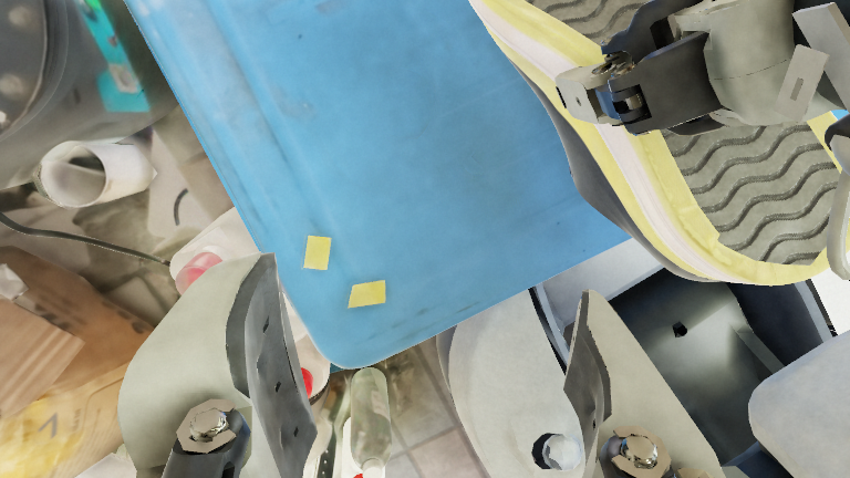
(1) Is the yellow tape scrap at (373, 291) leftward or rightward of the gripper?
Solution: left
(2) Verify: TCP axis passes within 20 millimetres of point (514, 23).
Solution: no
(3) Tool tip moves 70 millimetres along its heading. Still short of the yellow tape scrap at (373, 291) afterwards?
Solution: yes
